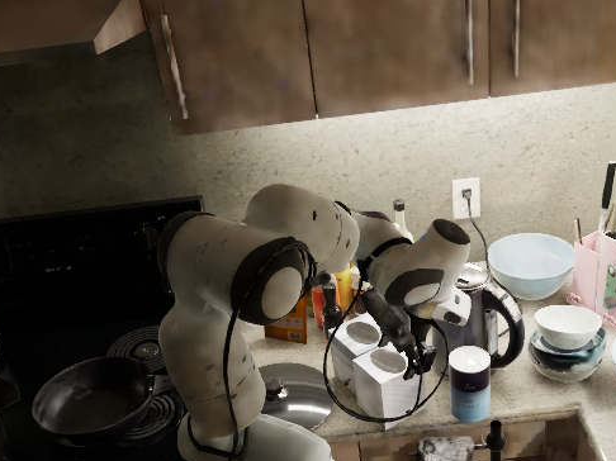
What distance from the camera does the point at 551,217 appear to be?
7.017 feet

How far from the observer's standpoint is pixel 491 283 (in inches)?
66.66

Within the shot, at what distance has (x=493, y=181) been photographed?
208.3 cm

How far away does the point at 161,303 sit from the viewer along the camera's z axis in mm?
2080

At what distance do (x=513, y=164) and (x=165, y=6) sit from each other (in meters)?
0.98

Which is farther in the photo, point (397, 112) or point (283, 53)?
point (397, 112)

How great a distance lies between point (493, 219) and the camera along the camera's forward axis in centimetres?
213.8

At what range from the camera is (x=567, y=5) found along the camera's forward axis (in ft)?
5.17

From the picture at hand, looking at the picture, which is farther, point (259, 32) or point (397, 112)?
point (397, 112)

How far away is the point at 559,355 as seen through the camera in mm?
1676

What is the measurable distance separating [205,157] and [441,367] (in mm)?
785

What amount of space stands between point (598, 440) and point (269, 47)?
3.355 feet

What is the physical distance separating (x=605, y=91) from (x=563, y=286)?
0.50 metres

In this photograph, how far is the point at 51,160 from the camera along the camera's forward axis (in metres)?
2.03

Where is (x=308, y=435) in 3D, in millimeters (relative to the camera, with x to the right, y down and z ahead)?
(2, 296, 1146)

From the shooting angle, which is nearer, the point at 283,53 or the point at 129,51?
the point at 283,53

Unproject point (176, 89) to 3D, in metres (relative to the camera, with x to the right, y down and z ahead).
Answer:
(-0.258, -0.278, 1.602)
